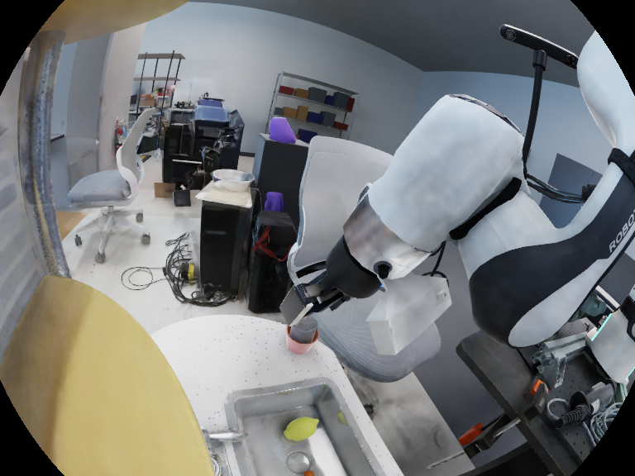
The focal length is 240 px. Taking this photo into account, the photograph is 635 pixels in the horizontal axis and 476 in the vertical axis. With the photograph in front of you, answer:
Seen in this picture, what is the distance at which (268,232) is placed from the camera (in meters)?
0.944

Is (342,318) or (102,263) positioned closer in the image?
(342,318)

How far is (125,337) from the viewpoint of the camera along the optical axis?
0.094m

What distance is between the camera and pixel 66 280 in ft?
0.333

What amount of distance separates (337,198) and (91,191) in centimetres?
132.1

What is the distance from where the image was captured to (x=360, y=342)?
1.913 feet

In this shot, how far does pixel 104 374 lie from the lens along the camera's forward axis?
0.070m

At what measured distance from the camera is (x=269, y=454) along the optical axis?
0.856 feet

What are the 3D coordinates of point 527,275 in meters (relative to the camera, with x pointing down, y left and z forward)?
(0.023, -0.128, 0.105)

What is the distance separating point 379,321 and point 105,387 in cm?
19.3

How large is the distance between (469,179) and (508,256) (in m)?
0.060

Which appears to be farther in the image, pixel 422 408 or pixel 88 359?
pixel 422 408

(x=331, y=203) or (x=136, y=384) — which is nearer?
(x=136, y=384)

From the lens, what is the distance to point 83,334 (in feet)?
0.266

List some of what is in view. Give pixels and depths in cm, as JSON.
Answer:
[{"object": "chair", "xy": [110, 183], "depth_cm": 101.4}, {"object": "pink mug", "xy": [295, 345], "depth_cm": 37.3}, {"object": "tap lever", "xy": [221, 433], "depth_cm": 20.3}, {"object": "white bowl", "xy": [245, 179], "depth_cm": 119.2}, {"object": "yellow lemon", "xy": [298, 427], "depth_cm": 28.9}]

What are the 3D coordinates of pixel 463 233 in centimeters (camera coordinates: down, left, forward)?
(-0.4, -12.8, 18.3)

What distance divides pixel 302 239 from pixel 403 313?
49.5 cm

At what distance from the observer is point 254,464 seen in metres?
0.237
